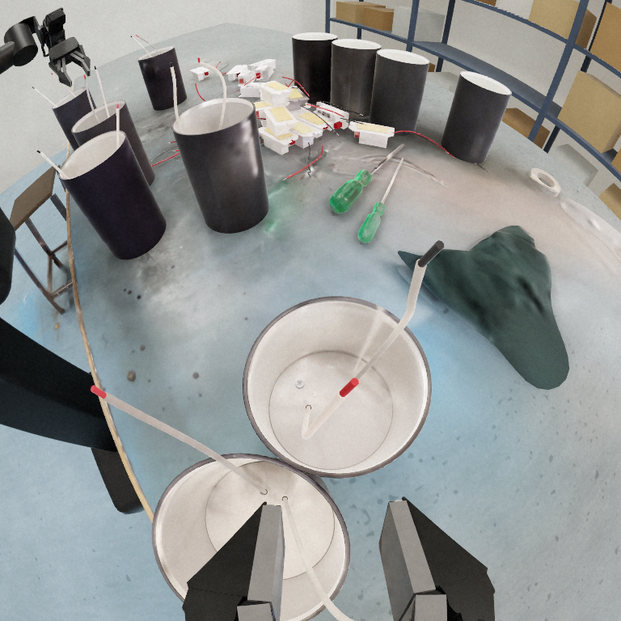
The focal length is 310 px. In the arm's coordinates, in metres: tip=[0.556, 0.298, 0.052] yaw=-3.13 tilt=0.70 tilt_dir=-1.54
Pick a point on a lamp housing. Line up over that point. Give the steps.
Lamp housing: pixel (231, 180)
Going straight down, the gripper lands at: (323, 495)
Gap right in the image ≈ -0.107 m
Gap up in the image ≈ 0.330 m
Image right, in the arm's axes = (cos(yaw), sin(yaw)) = (cos(-3.13), sin(-3.13)) = (-1.000, -0.012)
Image up, in the arm's axes = (-sin(yaw), cos(yaw)) = (0.012, -1.000)
Move = gap right * image right + gap up * image up = -0.107 * (-1.000, -0.012) + 0.330 * (0.012, -1.000) = (0.111, -0.329) m
Goal = tip + move = (0.556, 0.298) + (0.111, -0.329) = (0.667, -0.031) m
Distance to move = sqrt(0.111^2 + (-0.329)^2) = 0.347 m
Lined up to begin with (within 0.02 m)? 0.347 >= 0.02, so no
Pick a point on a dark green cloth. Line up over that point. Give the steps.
Dark green cloth: pixel (504, 285)
Going straight down, the gripper lands at: (323, 495)
Gap right in the image ≈ 0.242 m
Gap up in the image ≈ 0.221 m
Image right, in the arm's axes = (cos(yaw), sin(yaw)) = (cos(-3.13), sin(-3.13)) = (-1.000, -0.012)
Image up, in the arm's axes = (-sin(yaw), cos(yaw)) = (0.012, -1.000)
Move = gap right * image right + gap up * image up = 0.242 * (-1.000, -0.012) + 0.221 * (0.012, -1.000) = (-0.239, -0.224) m
Goal = tip + move = (0.556, 0.298) + (-0.239, -0.224) = (0.317, 0.074) m
Distance to move = sqrt((-0.239)^2 + (-0.224)^2) = 0.328 m
Lined up to begin with (within 0.02 m)? 0.328 >= 0.02, so no
